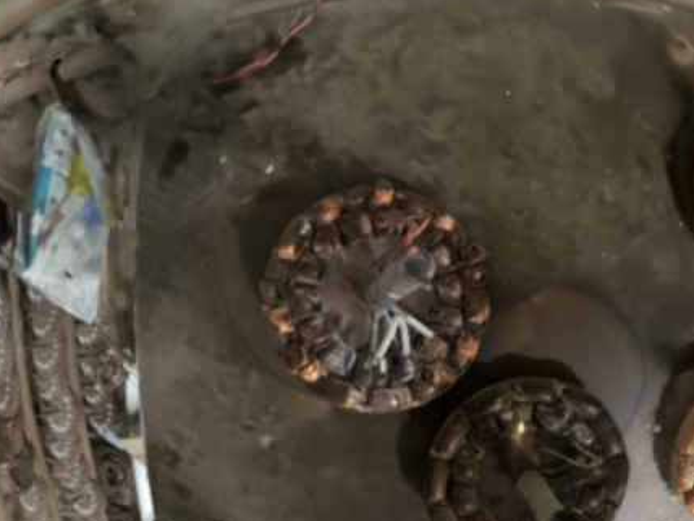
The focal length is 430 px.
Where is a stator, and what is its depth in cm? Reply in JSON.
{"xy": [397, 334], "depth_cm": 26.2}
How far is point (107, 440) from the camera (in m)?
1.047
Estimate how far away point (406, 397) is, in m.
0.252
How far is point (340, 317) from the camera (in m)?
0.259
